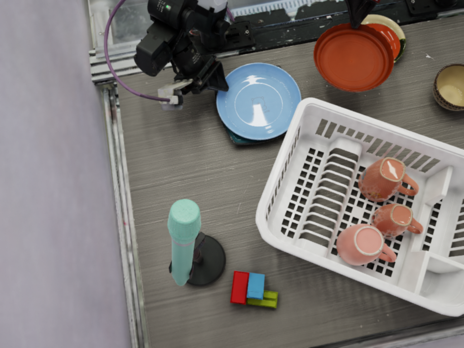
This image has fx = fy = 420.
What's the actual width of the orange scalloped plate at [341, 44]? Use a full sentence. The real width of the orange scalloped plate at [341, 44] is about 174 mm.
